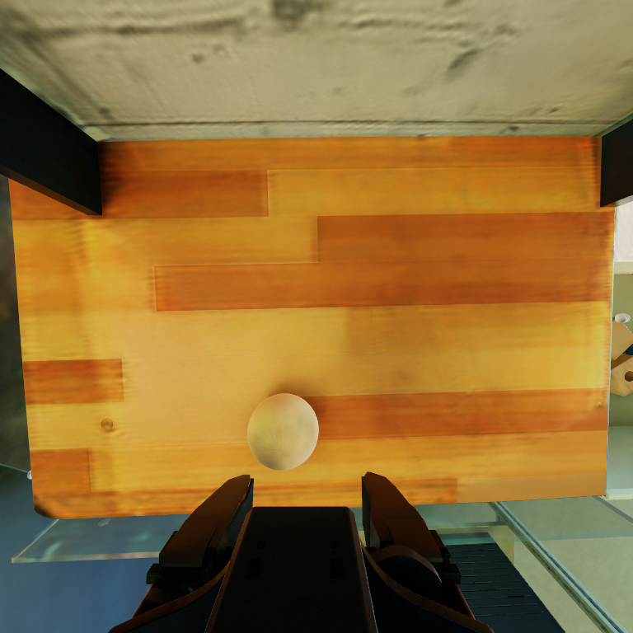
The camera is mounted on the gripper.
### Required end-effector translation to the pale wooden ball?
left: 0.011 metres; up: 0.024 metres; forward: 0.006 metres

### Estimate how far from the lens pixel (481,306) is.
0.178 metres

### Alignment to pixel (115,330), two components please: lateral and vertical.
left: 0.127 metres; up: 0.078 metres

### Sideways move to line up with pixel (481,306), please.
right: 0.115 metres

